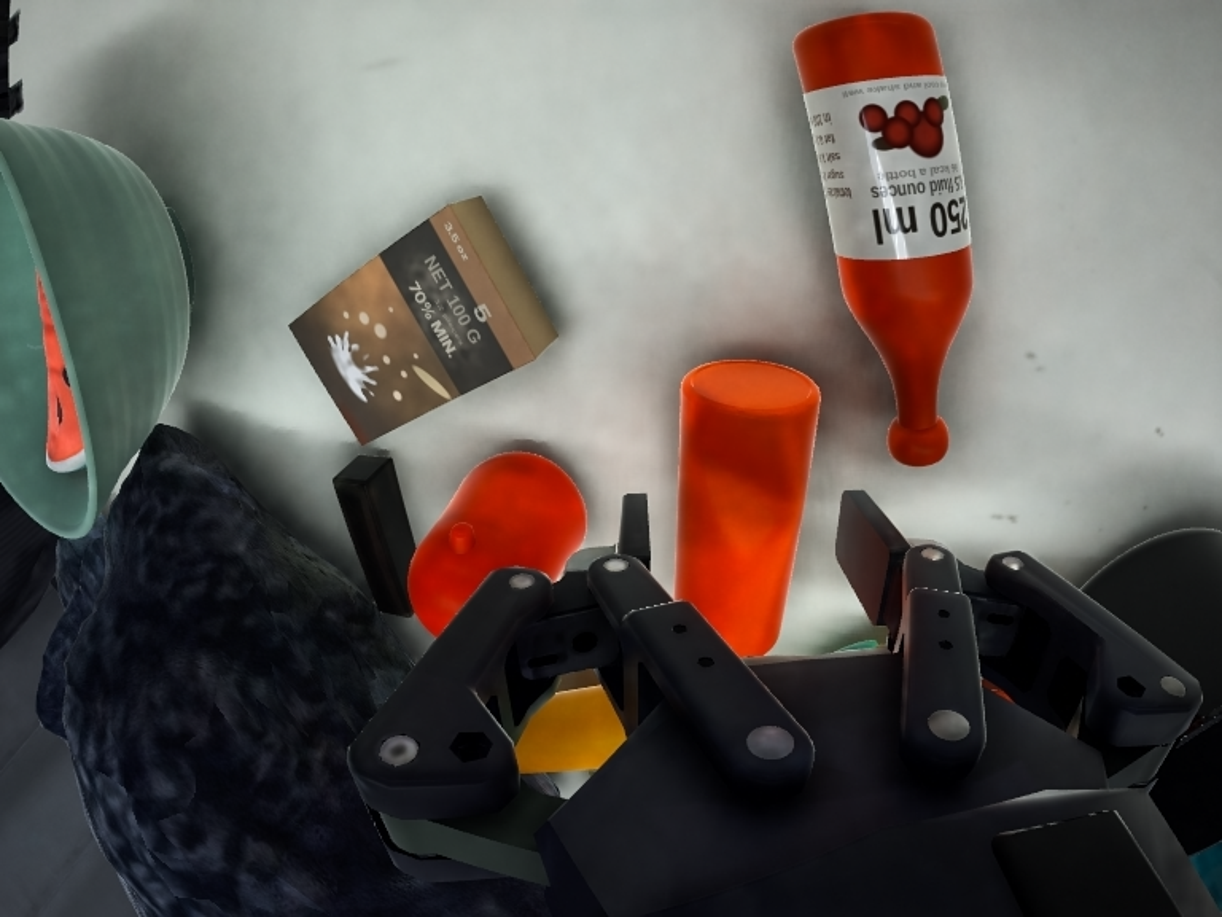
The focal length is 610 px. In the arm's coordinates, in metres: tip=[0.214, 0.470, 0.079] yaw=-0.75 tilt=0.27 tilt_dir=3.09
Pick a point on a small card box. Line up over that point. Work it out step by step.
Small card box: pixel (436, 344)
Going straight down, the gripper lands at: (747, 480)
Error right in the picture ≈ -0.087 m
Error up in the picture ≈ 0.047 m
Picture right, in the arm's axes = (cos(yaw), sin(yaw)) = (cos(-0.75), sin(-0.75)) = (0.732, -0.682)
Picture up, in the arm's axes = (-sin(yaw), cos(yaw)) = (0.682, 0.732)
Move = error right · picture right + error up · picture up = -0.087 · (0.732, -0.682) + 0.047 · (0.682, 0.732) = (-0.032, 0.094) m
Goal = tip + move = (0.214, 0.470) + (-0.032, 0.094) = (0.182, 0.564) m
Length of the move = √((-0.032)² + 0.094²) = 0.099 m
Lined up to begin with (within 0.02 m)? 0.099 ≥ 0.02, so no
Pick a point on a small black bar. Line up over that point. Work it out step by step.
Small black bar: pixel (390, 554)
Going straight down, the gripper lands at: (747, 480)
Error right in the picture ≈ -0.126 m
Error up in the picture ≈ -0.038 m
Picture right, in the arm's axes = (cos(yaw), sin(yaw)) = (cos(-0.75), sin(-0.75)) = (0.732, -0.682)
Picture up, in the arm's axes = (-sin(yaw), cos(yaw)) = (0.682, 0.732)
Move = error right · picture right + error up · picture up = -0.126 · (0.732, -0.682) + (-0.038) · (0.682, 0.732) = (-0.118, 0.058) m
Goal = tip + move = (0.214, 0.470) + (-0.118, 0.058) = (0.096, 0.528) m
Length of the move = √((-0.118)² + 0.058²) = 0.131 m
Lined up to begin with (within 0.02 m)? 0.131 ≥ 0.02, so no
